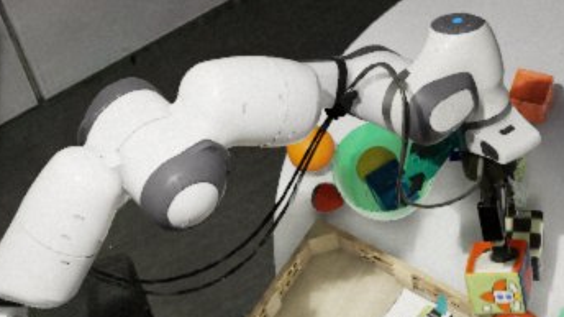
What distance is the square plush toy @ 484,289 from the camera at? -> 3.11m
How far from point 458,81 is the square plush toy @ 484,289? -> 0.36m
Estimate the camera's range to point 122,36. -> 4.31m
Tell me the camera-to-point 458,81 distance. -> 2.89m
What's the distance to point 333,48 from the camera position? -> 4.33m
